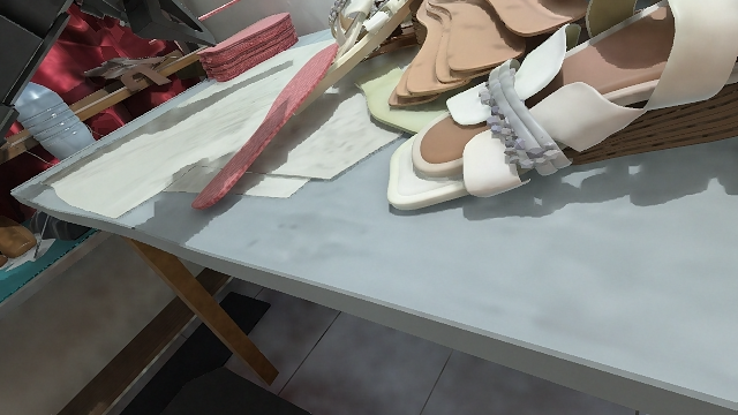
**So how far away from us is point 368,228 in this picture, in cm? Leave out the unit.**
21.8

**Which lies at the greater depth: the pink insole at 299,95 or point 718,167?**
pink insole at 299,95

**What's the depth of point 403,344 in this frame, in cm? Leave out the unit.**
103.0

